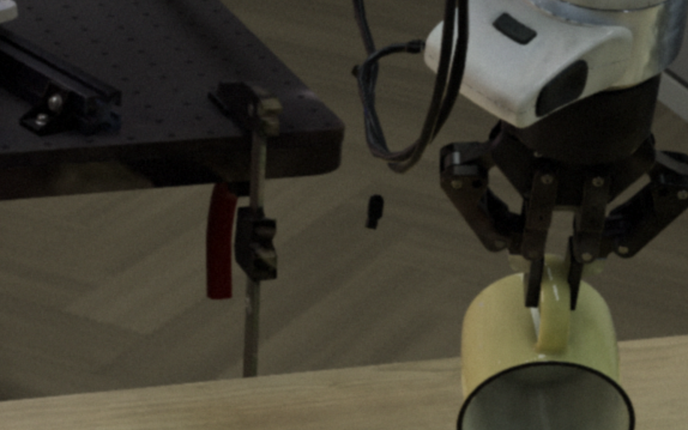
How far away from the viewer does the spot at x=287, y=132 sit?
=> 1.65 m.
what is distance of the yellow cup at pixel x=553, y=356 to the camera
=> 1.21 m.
Roughly how far is the spot at x=215, y=259 from the yellow cup at pixel x=553, y=356 in the actual scene?
=> 0.57 m.
Please identify which of the spot at x=462, y=44 and the spot at x=52, y=363 is nearest the camera.
=> The spot at x=462, y=44.
How far is the spot at x=321, y=325 from where the picture was taken?
=> 3.18 m.
How far is the spot at x=52, y=363 located from the spot at x=176, y=392?
=> 1.62 m.
